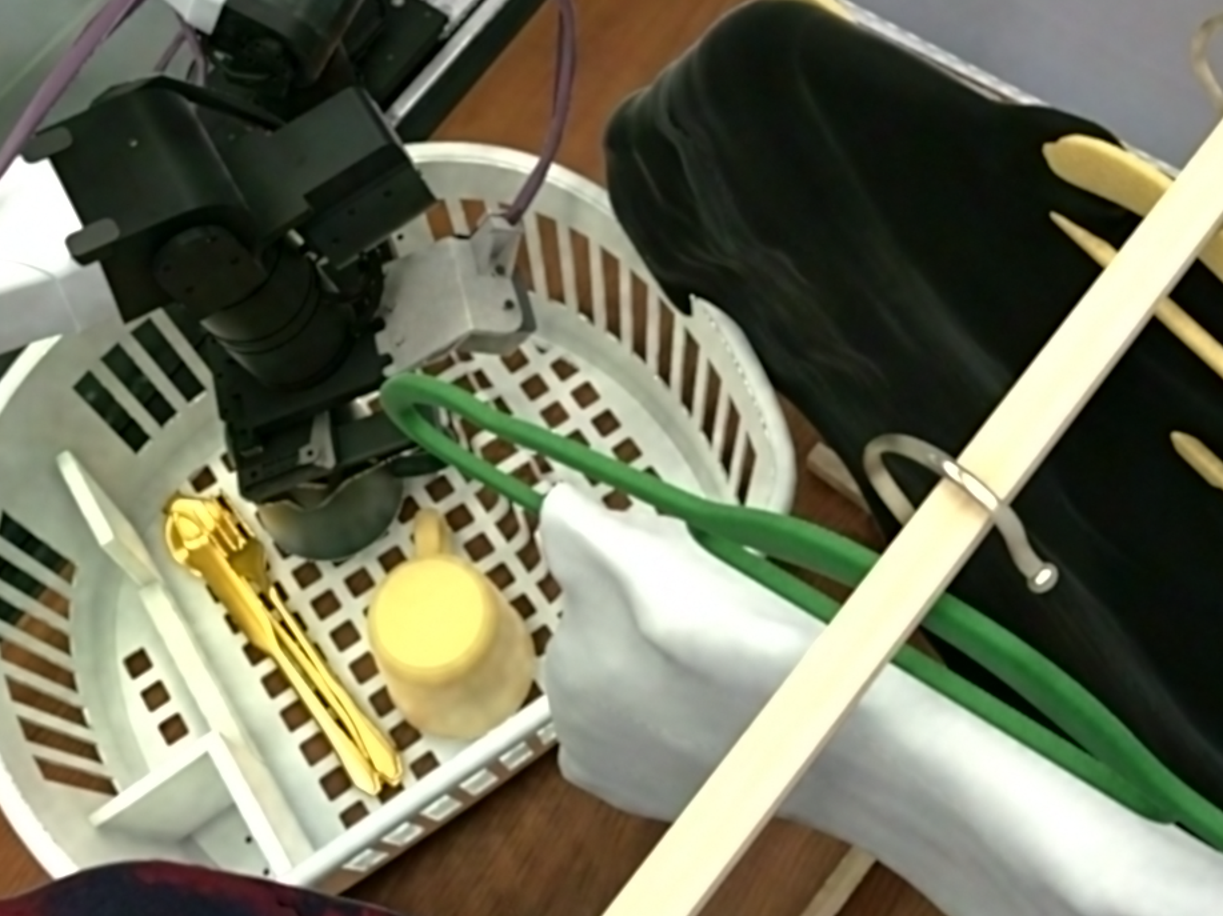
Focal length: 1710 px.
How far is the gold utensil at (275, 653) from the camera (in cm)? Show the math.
True size ~ 20.2 cm
Opposite edges: (173, 510), (376, 794)
Size in pixels = sqrt((376 - 173)**2 + (794 - 510)**2) = 349 px
Depth = focal length * true size / size in pixels = 1710 * 20.2 / 349 = 99.0 cm
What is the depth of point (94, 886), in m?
0.477
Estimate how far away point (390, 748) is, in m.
0.919
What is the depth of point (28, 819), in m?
0.767
